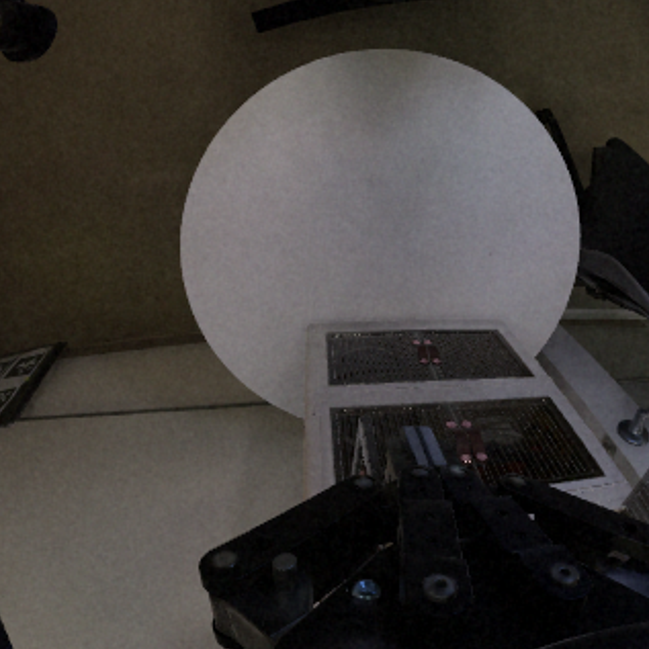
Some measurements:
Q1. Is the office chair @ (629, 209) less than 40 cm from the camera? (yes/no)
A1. no

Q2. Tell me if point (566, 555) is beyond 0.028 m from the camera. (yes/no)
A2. yes

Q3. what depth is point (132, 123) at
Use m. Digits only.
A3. 1.354

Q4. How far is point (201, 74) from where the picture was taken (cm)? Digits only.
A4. 129.6

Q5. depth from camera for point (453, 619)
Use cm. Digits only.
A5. 5.3

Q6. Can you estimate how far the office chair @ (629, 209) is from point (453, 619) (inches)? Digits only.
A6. 56.3

